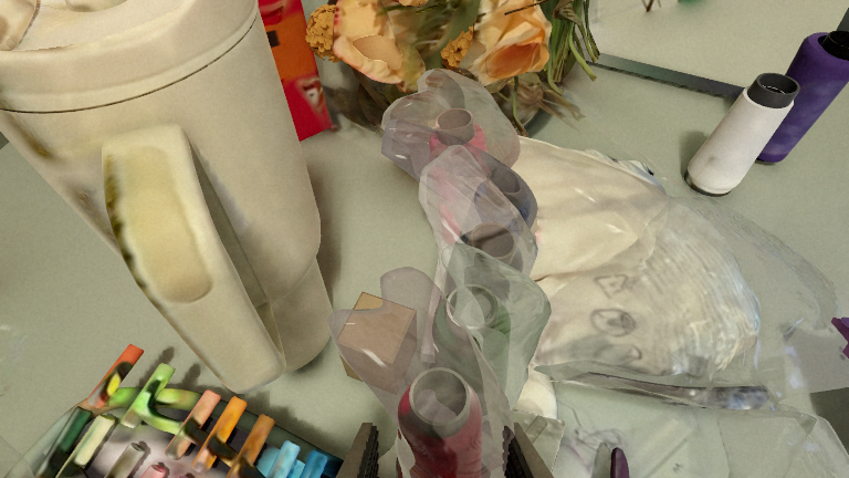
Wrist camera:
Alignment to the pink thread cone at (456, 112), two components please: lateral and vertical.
14 millimetres right; 177 millimetres up
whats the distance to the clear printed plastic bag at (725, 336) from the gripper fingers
258 millimetres
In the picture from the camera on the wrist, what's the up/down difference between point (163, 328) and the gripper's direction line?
16 millimetres up
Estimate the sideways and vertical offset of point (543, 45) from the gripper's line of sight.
98 millimetres right; 261 millimetres up
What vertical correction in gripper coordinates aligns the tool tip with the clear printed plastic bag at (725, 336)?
18 millimetres up
